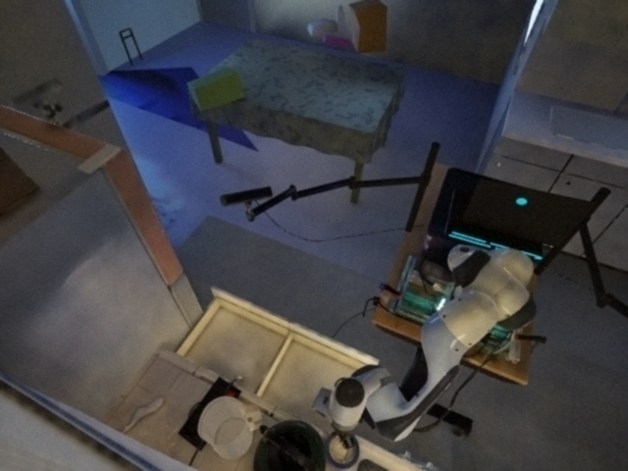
What's the distance to pixel (569, 225) from the camera position (feet)? Round it. It's 4 feet away.
Is the dark green kettle @ (316, 444) further back in the scene than the table @ (349, 129)? nope
How far is the laptop @ (501, 224) from where the picture was taken (feet)? Round it. It's roughly 5 feet from the lens.
does the camera sit more than 10 feet from the translucent plastic pitcher @ (223, 429) nope
Which is nearer in depth, pixel (155, 368) or pixel (550, 432)? Pixel (155, 368), it seems.
